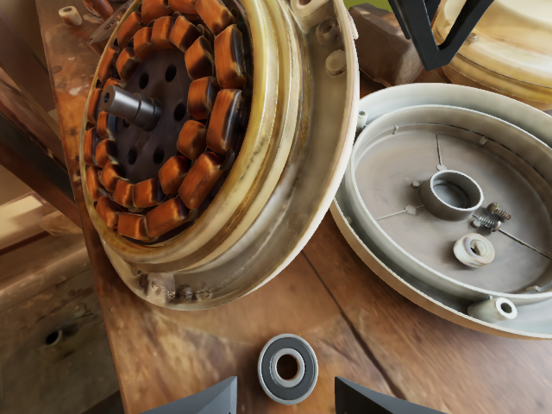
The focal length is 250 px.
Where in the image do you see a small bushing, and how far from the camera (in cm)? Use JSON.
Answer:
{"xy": [484, 249], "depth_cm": 16.6}

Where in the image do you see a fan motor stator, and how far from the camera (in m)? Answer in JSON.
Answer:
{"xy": [196, 140], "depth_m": 0.100}

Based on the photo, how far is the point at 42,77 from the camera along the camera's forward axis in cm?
50.5

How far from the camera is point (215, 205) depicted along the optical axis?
95mm

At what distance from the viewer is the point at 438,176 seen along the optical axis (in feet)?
0.641

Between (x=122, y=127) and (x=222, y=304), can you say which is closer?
(x=222, y=304)

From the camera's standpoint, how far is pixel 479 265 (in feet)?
0.531

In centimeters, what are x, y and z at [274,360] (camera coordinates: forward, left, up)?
(13.5, 0.1, -8.2)

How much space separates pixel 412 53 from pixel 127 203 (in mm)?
268

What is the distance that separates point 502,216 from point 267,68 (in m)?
0.200

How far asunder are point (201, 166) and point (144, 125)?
0.051m

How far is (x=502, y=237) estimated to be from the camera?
0.585 feet

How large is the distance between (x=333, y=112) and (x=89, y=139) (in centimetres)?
14.3

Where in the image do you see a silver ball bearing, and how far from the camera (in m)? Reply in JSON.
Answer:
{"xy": [304, 385], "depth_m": 0.130}

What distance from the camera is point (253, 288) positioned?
104 mm

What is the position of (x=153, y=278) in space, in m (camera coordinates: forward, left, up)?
(0.139, 0.067, -0.039)

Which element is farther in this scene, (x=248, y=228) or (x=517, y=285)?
(x=517, y=285)

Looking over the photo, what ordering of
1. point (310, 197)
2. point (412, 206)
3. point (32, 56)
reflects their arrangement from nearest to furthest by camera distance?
point (310, 197)
point (412, 206)
point (32, 56)

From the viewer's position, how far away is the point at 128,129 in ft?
0.457

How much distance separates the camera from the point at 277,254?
4.19 inches
